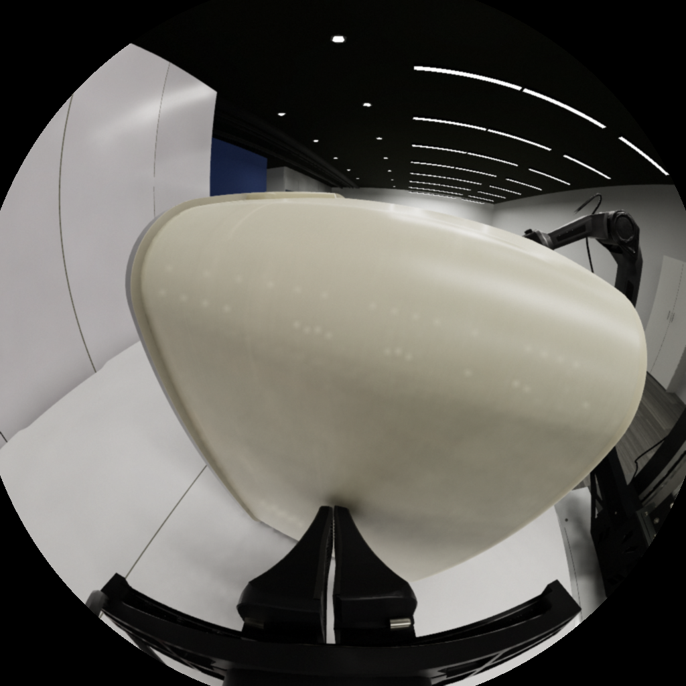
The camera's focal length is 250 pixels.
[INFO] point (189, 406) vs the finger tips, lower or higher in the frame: higher
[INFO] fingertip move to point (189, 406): left: 87 mm, up: 54 mm, forward: 20 mm
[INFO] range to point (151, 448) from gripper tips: 425 mm
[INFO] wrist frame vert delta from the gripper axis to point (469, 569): down: 193 mm
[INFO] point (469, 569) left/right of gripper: right
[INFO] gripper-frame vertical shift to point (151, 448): down: 109 mm
